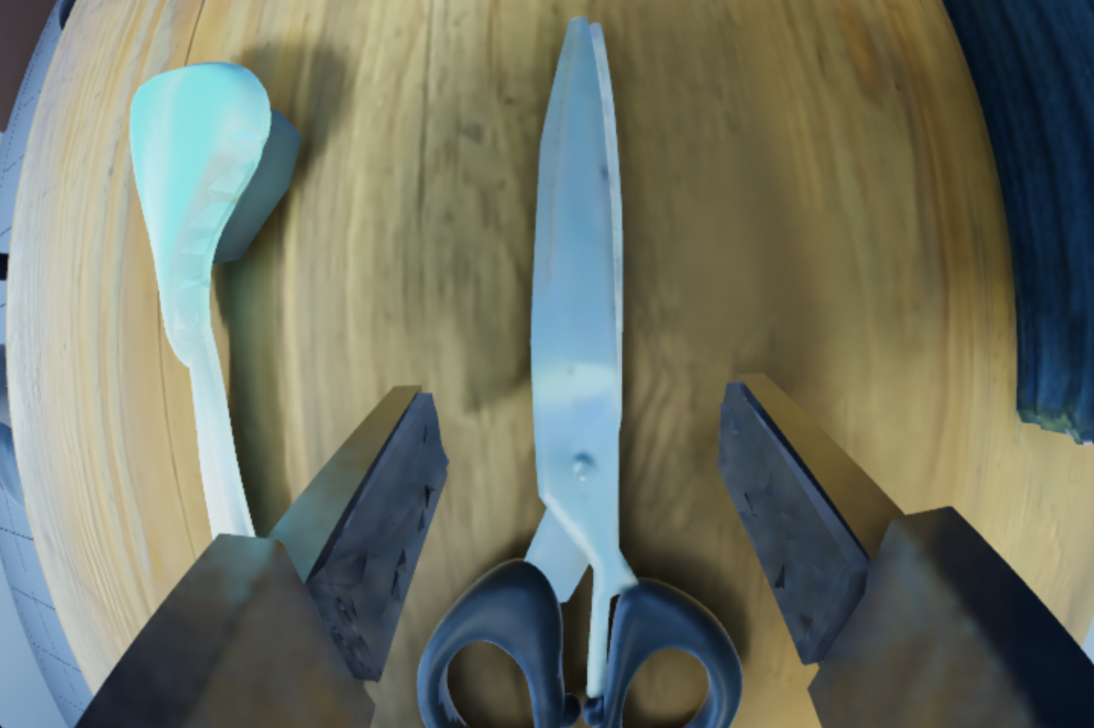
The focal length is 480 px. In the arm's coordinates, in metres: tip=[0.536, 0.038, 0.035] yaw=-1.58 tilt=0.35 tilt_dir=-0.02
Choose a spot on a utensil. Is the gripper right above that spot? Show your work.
Utensil: at (210, 119)
Where the gripper would land: (580, 421)
Gap right in the image ≈ -0.063 m
Gap up in the image ≈ 0.057 m
Image right, in the arm's axes = (cos(yaw), sin(yaw)) = (cos(-1.58), sin(-1.58)) = (-0.009, -1.000)
Image up, in the arm's axes = (-sin(yaw), cos(yaw)) = (1.000, -0.009)
Move = gap right × image right + gap up × image up = -0.063 × (-0.009, -1.000) + 0.057 × (1.000, -0.009) = (0.058, 0.062) m
Goal = tip + move = (0.536, 0.038) + (0.058, 0.062) = (0.594, 0.100) m
Distance to move = √(0.058² + 0.062²) = 0.085 m
Lined up (within 0.02 m)? 0.085 ≥ 0.02, so no
